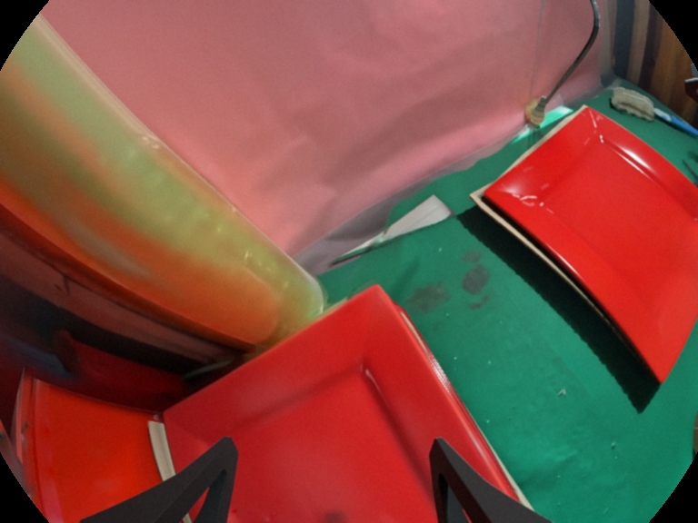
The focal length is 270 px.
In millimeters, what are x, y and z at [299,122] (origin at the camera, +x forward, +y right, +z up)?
(240, -48, 135)

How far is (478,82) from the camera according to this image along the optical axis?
0.816 ft

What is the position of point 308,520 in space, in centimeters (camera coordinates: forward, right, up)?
(13.6, -3.0, -19.1)

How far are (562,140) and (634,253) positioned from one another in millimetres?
156

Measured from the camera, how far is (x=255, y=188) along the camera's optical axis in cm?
27.0

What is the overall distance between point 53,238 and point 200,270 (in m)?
0.098

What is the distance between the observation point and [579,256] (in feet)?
0.594

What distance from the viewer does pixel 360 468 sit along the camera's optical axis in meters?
0.149

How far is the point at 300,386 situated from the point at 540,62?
47.9 cm

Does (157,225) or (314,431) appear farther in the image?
(314,431)

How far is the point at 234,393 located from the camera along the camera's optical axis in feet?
0.648

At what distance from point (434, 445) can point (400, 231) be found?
23.2cm

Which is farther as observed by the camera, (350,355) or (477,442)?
(350,355)

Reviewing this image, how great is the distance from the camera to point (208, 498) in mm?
70

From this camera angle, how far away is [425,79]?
0.236 m

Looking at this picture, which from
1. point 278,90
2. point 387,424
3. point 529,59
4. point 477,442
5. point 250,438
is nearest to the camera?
point 477,442

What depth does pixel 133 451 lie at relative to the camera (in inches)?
6.45
